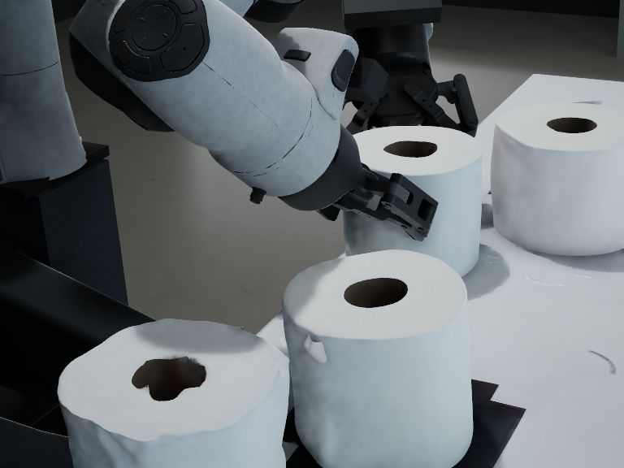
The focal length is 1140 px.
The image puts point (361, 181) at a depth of 88.4 cm.
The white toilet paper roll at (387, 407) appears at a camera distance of 72.8 cm.
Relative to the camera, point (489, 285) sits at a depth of 98.5 cm.
